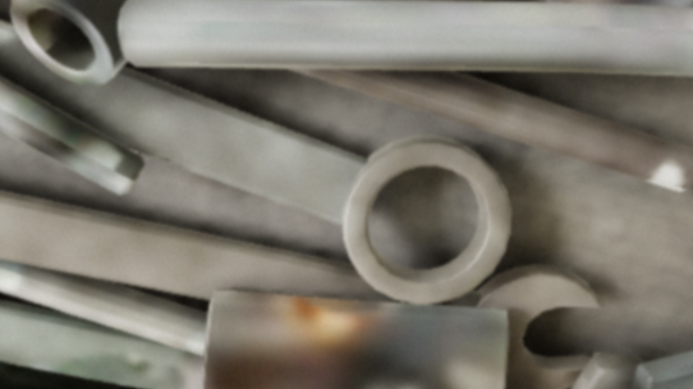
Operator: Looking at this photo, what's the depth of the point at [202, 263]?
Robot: approximately 9.9 centimeters
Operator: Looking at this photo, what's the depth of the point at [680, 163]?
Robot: approximately 9.0 centimeters
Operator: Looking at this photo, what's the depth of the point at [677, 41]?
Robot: approximately 7.5 centimeters
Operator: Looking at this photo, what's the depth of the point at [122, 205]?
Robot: approximately 10.5 centimeters
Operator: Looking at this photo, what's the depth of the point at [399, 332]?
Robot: approximately 9.8 centimeters
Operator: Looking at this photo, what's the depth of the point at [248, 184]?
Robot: approximately 9.3 centimeters
